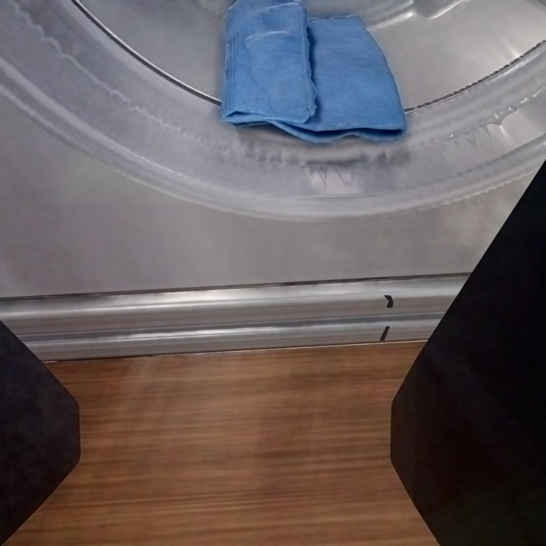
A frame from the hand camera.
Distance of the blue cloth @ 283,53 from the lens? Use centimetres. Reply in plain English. About 17.9 centimetres from the camera.
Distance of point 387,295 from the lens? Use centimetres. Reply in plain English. About 20.1 centimetres from the camera.
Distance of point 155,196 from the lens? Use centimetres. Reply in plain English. About 16.4 centimetres from the camera.
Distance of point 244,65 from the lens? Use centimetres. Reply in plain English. About 17.5 centimetres from the camera.
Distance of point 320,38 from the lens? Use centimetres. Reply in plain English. About 20.9 centimetres from the camera.
